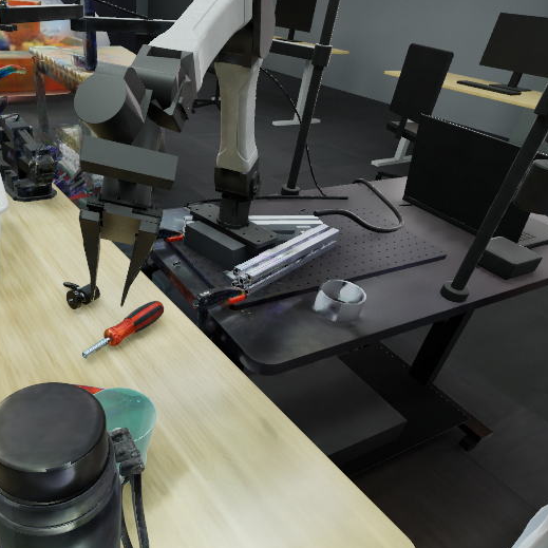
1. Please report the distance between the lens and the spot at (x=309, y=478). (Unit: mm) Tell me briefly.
I'd say 524mm.
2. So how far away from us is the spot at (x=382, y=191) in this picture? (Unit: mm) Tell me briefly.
The spot at (x=382, y=191) sits about 1581mm away.
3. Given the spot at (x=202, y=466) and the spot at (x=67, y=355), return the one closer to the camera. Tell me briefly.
the spot at (x=202, y=466)
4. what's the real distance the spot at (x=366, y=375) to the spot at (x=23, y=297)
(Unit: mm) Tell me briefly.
Best guess: 1376mm.
